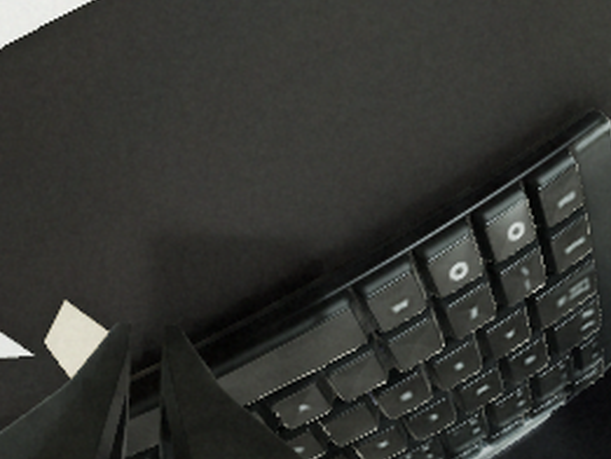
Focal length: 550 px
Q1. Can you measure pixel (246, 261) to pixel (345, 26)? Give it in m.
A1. 0.065 m

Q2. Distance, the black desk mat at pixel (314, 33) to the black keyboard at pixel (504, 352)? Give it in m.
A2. 0.111 m

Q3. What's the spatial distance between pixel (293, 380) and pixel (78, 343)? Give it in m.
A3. 0.062 m

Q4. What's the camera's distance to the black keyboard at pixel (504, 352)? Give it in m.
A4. 0.165 m

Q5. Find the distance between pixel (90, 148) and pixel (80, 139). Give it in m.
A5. 0.003 m

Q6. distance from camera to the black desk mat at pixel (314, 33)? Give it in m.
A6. 0.121 m

